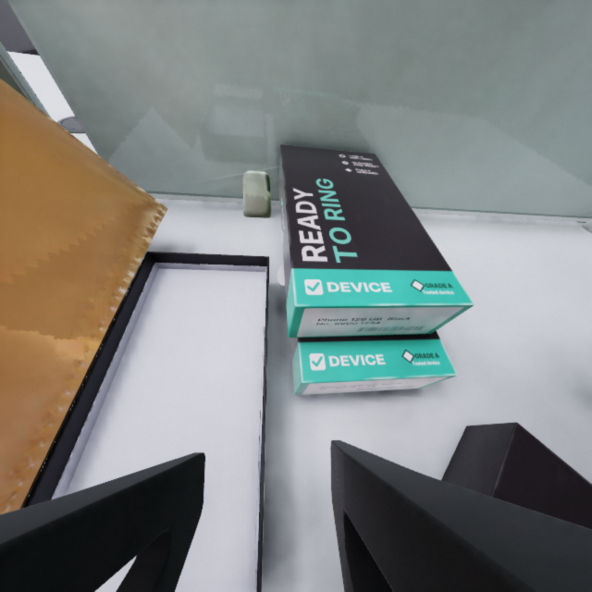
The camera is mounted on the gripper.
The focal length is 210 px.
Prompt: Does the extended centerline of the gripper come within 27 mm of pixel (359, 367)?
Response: no

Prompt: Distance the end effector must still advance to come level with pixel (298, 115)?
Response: about 125 mm

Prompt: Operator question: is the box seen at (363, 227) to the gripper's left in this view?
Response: no

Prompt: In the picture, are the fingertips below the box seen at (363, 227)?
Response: yes

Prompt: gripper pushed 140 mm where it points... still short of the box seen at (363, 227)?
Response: no

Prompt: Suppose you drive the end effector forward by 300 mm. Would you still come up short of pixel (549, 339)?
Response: no

